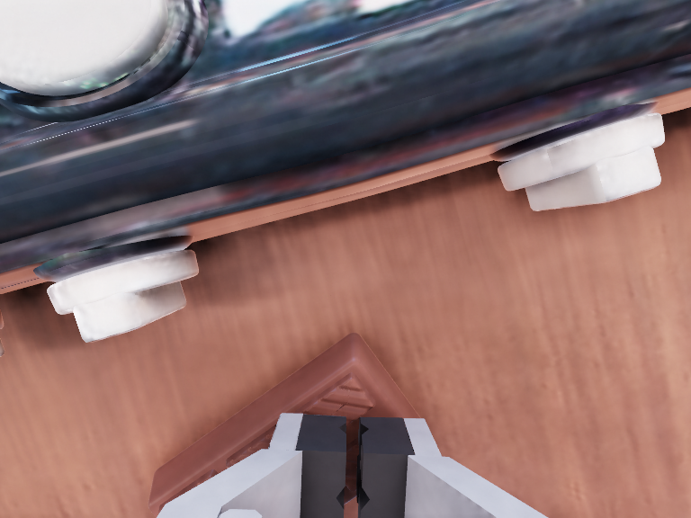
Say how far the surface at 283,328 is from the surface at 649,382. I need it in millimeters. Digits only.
95
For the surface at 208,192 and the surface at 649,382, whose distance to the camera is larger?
surface at 649,382
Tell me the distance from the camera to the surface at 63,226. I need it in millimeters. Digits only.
62
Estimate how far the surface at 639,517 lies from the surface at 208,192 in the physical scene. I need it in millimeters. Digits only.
132
